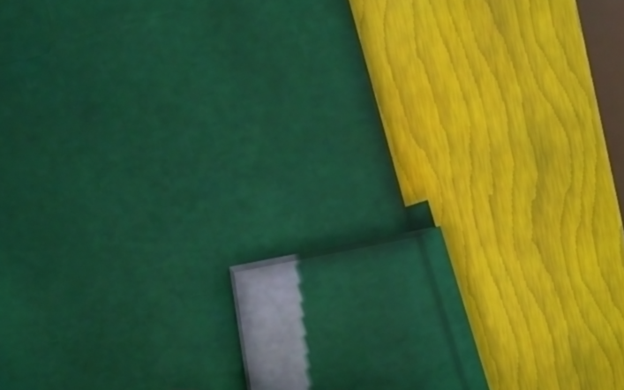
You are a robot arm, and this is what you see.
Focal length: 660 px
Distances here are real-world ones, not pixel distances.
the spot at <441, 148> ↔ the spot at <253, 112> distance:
5.0 cm.
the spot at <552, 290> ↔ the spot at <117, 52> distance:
12.9 cm.
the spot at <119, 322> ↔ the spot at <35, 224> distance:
3.3 cm.
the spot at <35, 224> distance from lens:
16.6 cm.
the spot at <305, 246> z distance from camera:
16.9 cm.
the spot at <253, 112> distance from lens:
16.4 cm.
